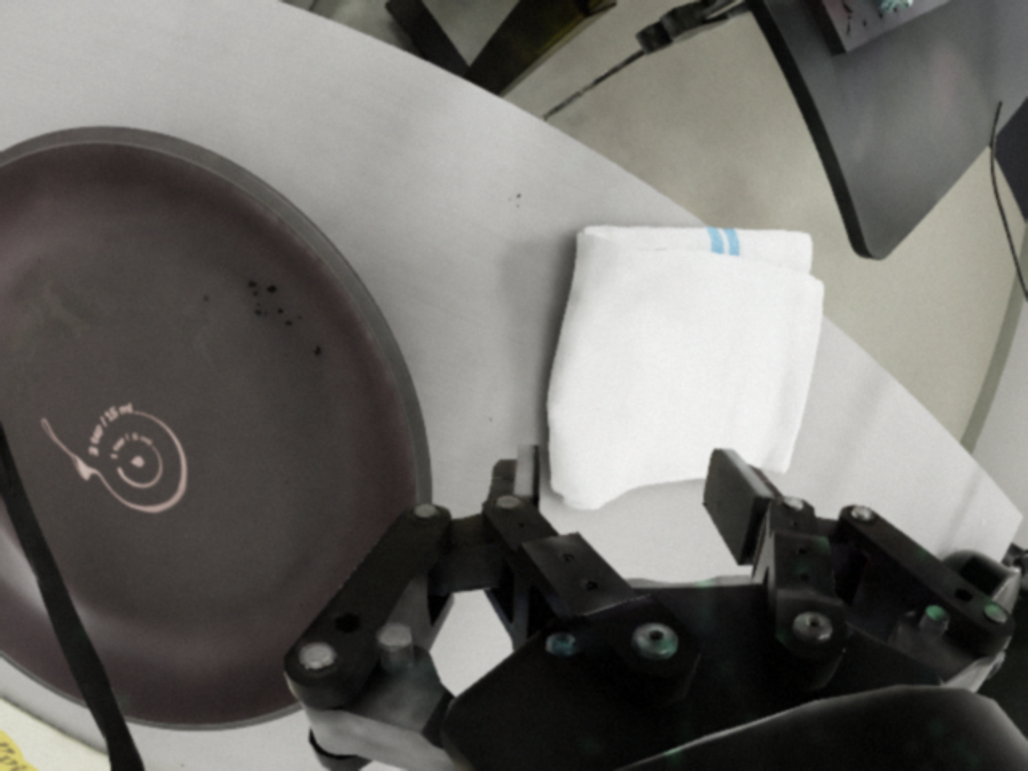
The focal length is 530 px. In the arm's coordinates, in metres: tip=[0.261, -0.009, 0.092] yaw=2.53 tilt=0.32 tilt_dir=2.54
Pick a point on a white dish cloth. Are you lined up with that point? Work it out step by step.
White dish cloth: pixel (636, 391)
Where the gripper would land: (513, 374)
Gap right in the picture ≈ 0.062 m
Gap up in the picture ≈ -0.007 m
Picture right, in the arm's axes = (cos(yaw), sin(yaw)) = (cos(2.53), sin(2.53)) = (-0.819, 0.574)
Picture up, in the arm's axes = (-sin(yaw), cos(yaw)) = (-0.574, -0.819)
Move = gap right * picture right + gap up * picture up = 0.062 * (-0.819, 0.574) + (-0.007) * (-0.574, -0.819) = (-0.047, 0.041) m
New position = tip + move = (0.261, -0.009) + (-0.047, 0.041) = (0.214, 0.032) m
Distance to move = sqrt((-0.047)^2 + 0.041^2) = 0.062 m
Lined up (within 0.02 m)? 0.062 >= 0.02, so no
